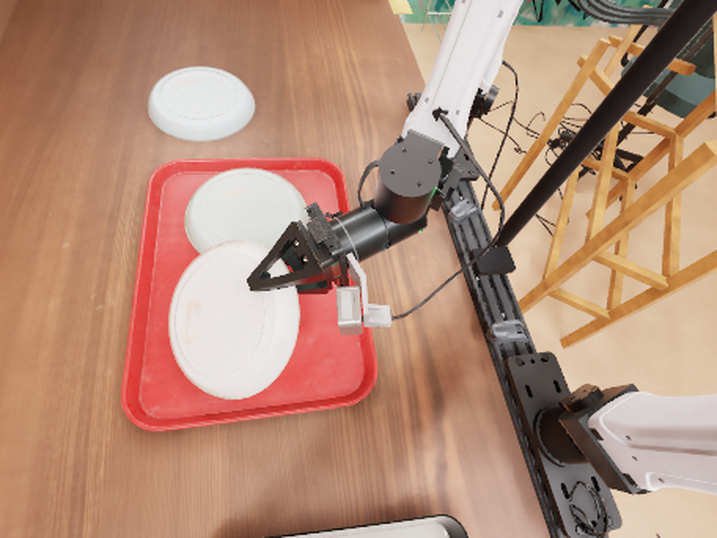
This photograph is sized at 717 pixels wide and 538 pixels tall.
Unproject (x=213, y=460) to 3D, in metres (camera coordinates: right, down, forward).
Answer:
(-0.165, 0.217, 0.433)

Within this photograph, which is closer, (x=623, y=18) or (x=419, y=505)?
(x=419, y=505)

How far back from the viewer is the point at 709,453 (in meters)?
0.21

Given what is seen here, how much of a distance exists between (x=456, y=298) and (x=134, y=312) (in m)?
0.44

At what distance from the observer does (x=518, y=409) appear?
0.49 m

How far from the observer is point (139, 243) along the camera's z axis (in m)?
0.56

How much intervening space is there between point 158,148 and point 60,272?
0.25 metres

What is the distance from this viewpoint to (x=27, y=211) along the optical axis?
557 millimetres

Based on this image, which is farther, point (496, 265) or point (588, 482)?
point (496, 265)

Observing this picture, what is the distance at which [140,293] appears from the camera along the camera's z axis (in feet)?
1.65

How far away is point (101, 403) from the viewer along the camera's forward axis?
1.465ft

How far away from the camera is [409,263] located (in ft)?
1.96

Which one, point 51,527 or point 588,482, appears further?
point 588,482

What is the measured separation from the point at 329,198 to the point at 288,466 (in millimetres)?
395

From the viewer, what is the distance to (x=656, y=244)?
5.691ft

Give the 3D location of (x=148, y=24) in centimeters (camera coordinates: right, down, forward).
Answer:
(-43.0, -49.9, 80.3)

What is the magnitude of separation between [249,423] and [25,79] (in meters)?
0.72
